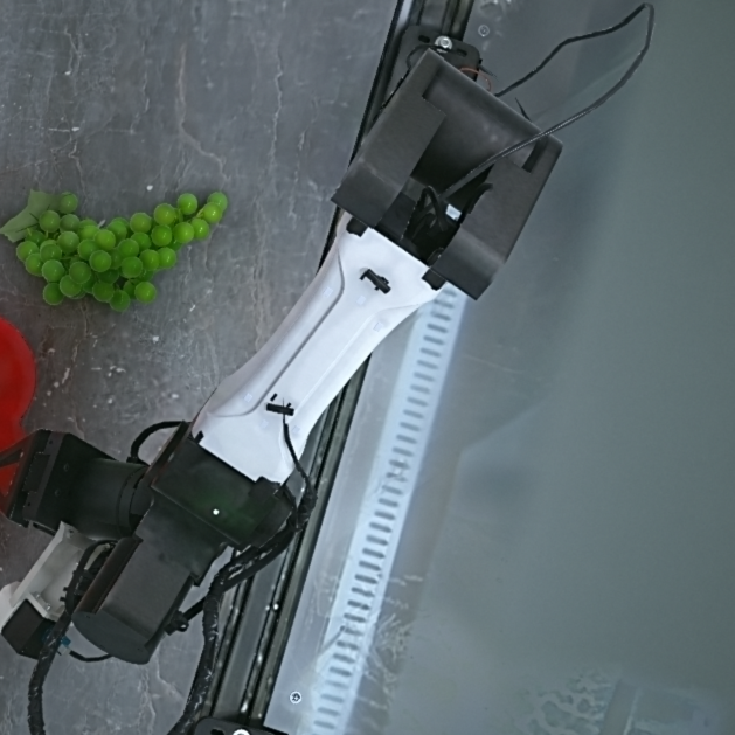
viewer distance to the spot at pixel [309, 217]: 99.7 cm
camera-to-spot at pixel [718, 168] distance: 108.9 cm
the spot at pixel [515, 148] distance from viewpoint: 58.0 cm
